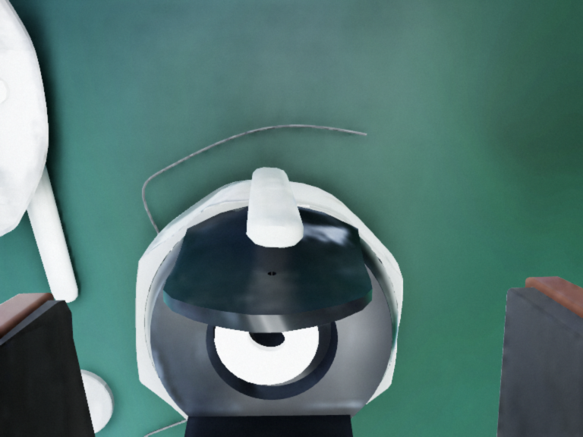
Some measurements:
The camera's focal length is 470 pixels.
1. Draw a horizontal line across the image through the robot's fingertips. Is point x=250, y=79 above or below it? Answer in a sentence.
Point x=250, y=79 appears above the robot's fingertips in the image.
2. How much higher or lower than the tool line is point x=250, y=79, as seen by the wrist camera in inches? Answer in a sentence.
The TCP, moving up or down in the tool frame to center on point x=250, y=79, needs to go 2.2 inches up.
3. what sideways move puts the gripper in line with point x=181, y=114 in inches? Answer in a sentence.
I need to move sideways to line up with point x=181, y=114, and the move is 2.1 inches left.
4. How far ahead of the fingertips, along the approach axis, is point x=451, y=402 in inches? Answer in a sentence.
Ignoring sideways offset, point x=451, y=402 is ahead of the fingertips along the tool axis by 7.9 inches.
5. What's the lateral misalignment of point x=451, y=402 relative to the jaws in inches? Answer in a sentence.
I need to move sideways to line up with point x=451, y=402, and the move is 4.1 inches right.
